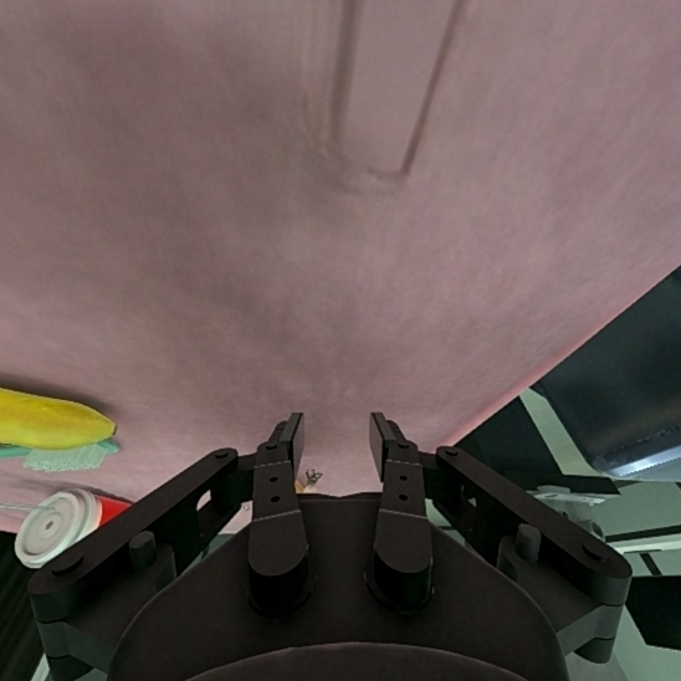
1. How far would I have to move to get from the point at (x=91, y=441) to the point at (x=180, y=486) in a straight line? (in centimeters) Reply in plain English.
Looks like 16.9 cm.
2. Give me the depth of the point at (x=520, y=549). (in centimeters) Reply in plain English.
Close to 6.3 cm.
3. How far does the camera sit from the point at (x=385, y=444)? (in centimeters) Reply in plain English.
The camera is 11.4 cm from the point at (x=385, y=444).
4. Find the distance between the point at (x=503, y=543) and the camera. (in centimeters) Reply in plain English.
Roughly 6.7 cm.
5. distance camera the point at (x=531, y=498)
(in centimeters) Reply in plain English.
Estimated at 7.5 cm.
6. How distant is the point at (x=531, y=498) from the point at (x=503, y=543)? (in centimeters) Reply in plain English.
Approximately 1.7 cm.
